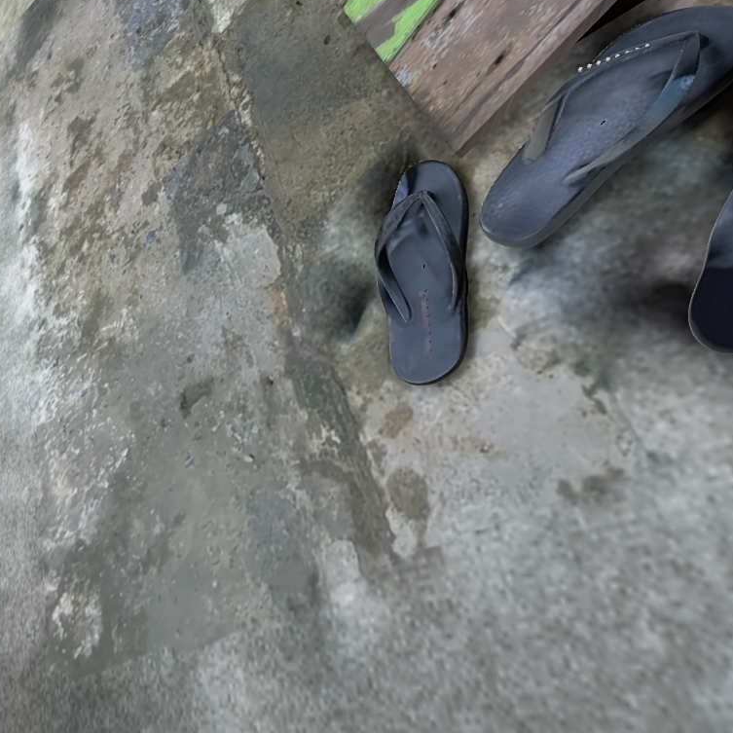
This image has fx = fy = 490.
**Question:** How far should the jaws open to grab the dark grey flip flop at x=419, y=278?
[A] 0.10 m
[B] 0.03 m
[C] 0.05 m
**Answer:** A

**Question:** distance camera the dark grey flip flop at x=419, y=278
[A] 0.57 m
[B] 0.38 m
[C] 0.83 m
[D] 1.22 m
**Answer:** A

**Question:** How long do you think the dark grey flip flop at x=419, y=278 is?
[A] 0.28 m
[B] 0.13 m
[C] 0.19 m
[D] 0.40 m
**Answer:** A

